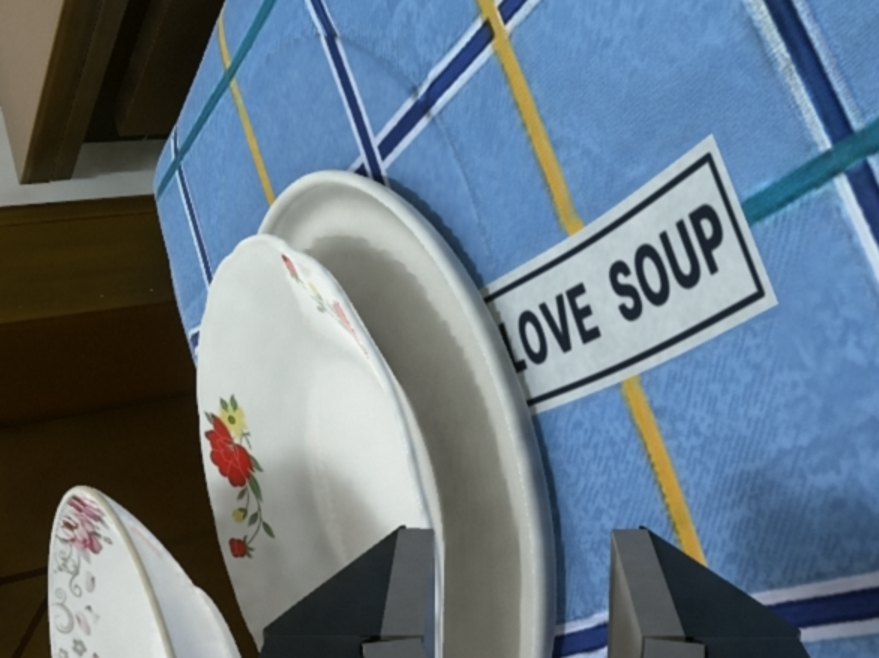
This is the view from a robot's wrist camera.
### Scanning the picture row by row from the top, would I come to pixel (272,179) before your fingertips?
yes

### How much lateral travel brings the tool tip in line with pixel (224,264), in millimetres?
left 97

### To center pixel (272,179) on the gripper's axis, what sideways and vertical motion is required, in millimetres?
left 87 / up 46

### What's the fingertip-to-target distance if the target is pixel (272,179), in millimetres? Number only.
271

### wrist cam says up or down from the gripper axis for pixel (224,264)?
up

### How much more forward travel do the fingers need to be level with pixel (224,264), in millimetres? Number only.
208

